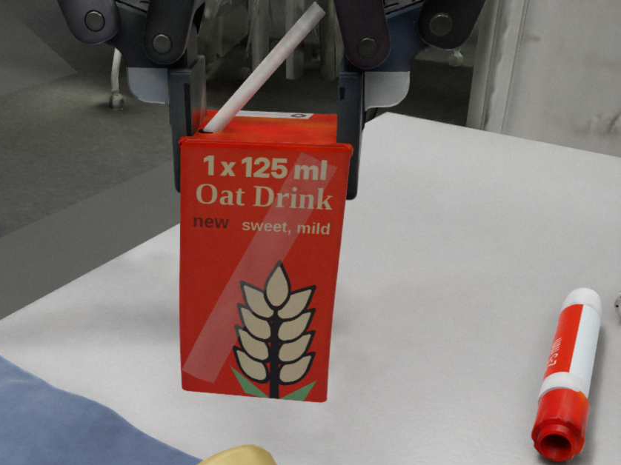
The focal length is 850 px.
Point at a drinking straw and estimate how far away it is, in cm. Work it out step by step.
Position in the image: (290, 41)
Opposite edges: (211, 131), (320, 7)
Span in pixels = sqrt((320 - 211)^2 + (131 - 7)^2) = 165 px
Real span ≈ 4.6 cm
Depth = focal length * real span / span in pixels = 850 * 4.6 / 165 = 23.7 cm
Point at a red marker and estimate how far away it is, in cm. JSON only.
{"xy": [584, 316], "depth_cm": 38.0}
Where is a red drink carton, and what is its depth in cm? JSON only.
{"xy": [295, 202], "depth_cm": 24.3}
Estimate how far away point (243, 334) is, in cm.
26.6
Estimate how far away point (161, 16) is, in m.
0.226
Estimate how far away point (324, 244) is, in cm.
24.9
